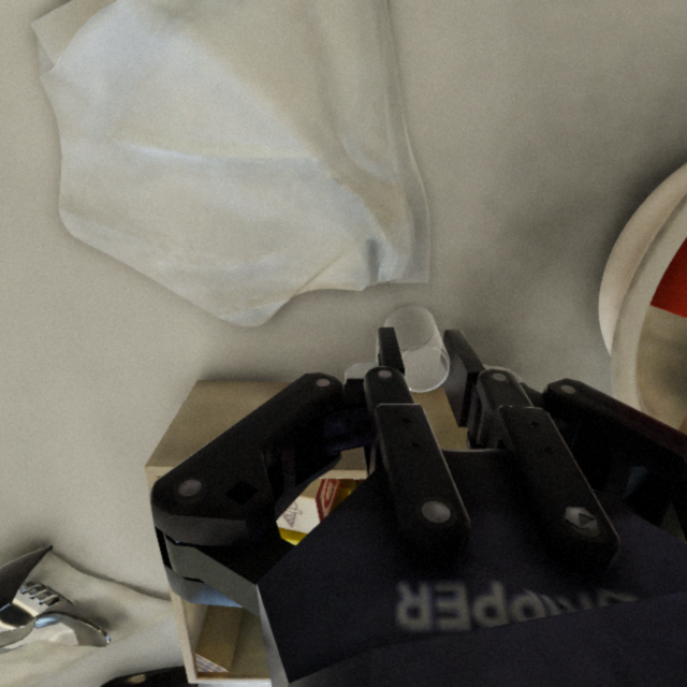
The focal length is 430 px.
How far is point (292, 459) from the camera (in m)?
0.108
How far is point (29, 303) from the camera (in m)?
0.187
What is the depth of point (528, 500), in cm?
8.3
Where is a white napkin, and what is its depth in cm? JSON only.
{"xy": [304, 184], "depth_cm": 16.0}
